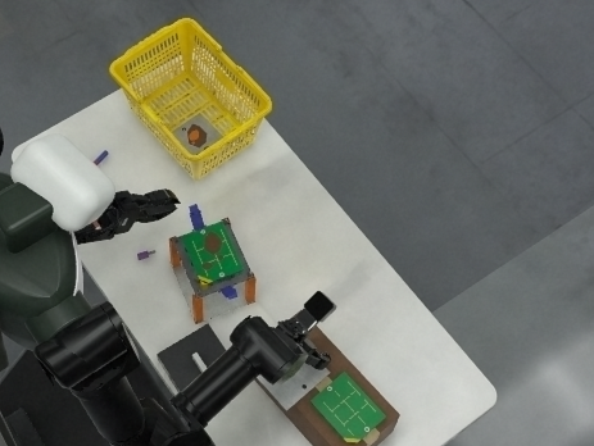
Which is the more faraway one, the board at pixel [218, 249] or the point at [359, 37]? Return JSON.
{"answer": "point at [359, 37]"}
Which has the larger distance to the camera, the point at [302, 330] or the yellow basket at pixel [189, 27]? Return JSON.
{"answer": "yellow basket at pixel [189, 27]"}
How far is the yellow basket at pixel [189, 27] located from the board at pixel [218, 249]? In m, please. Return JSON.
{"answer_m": 0.62}
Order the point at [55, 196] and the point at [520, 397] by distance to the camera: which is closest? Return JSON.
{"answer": "point at [55, 196]"}
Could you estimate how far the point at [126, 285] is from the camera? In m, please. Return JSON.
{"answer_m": 2.64}
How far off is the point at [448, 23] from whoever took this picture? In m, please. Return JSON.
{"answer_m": 3.88}
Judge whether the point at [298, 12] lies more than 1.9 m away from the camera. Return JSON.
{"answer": true}
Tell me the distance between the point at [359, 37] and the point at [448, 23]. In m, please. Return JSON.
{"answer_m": 0.32}
